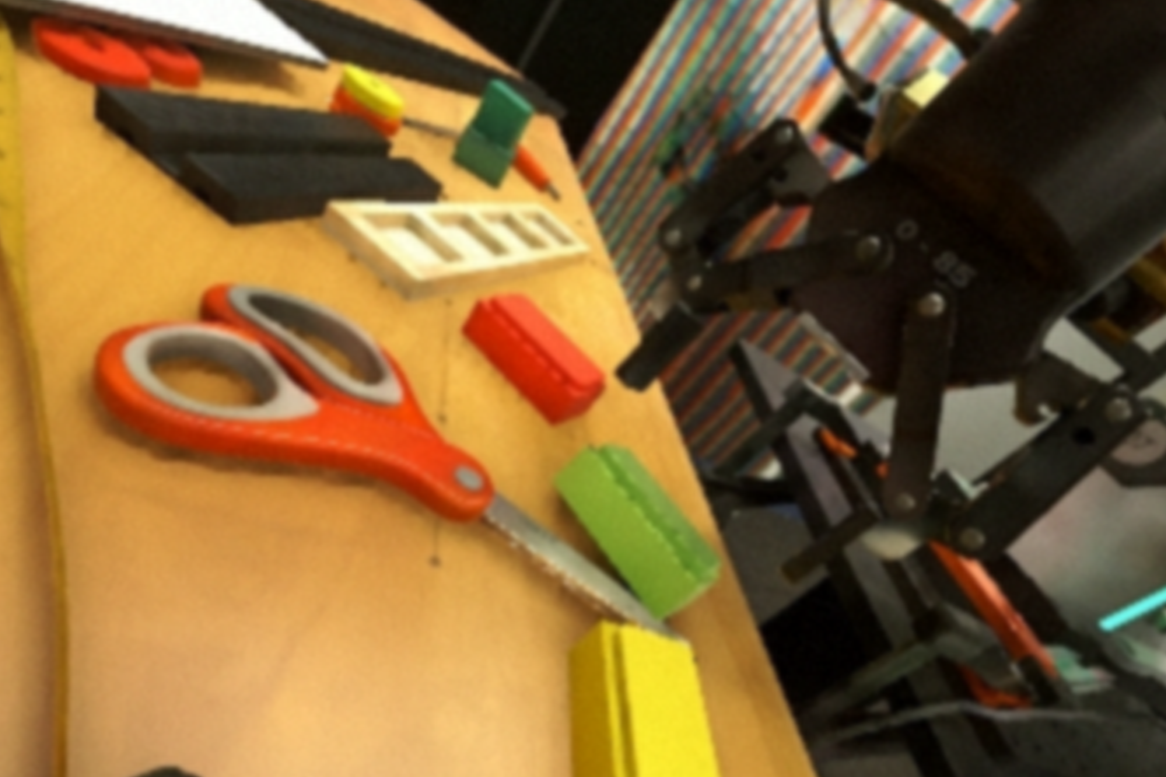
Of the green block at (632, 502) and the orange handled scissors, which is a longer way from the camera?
I'd go with the green block.
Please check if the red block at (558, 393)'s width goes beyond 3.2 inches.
no
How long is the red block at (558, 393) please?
2.7 inches end to end.
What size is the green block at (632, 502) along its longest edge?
It measures roughly 2.6 inches.
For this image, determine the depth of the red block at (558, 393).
It's 10.0 inches away.
